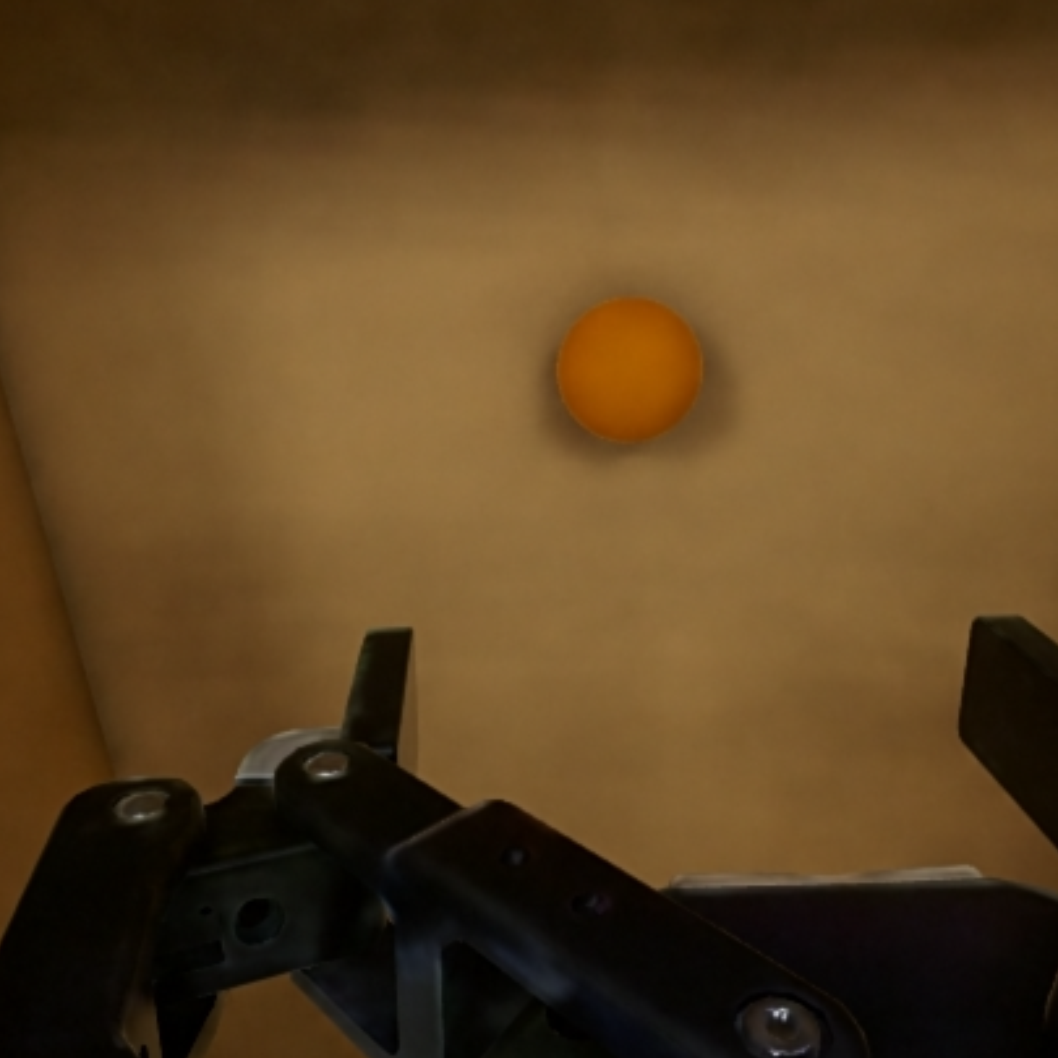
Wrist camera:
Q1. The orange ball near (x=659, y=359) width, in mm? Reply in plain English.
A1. The span of the orange ball near (x=659, y=359) from edge to edge is 39mm.

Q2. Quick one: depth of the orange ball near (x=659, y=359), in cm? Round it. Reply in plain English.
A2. From the viewpoint of this photo, the orange ball near (x=659, y=359) is 26cm away.

